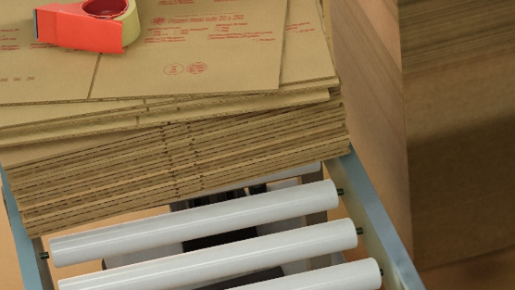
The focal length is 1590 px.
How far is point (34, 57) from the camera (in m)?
2.523
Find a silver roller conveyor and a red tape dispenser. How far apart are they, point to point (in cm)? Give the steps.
Silver roller conveyor: at (123, 238), depth ~ 248.4 cm
Red tape dispenser: at (104, 31), depth ~ 247.5 cm
Offset in the image plane ~ 32.5 cm
Depth offset = 248.4 - 247.5 = 0.9 cm
Distance = sqrt(offset in the image plane**2 + depth offset**2) = sqrt(32.5**2 + 0.9**2) = 32.5 cm
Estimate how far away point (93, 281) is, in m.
2.404
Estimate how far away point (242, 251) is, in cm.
242.4
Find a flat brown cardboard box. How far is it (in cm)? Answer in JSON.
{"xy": [320, 85], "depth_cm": 238.3}
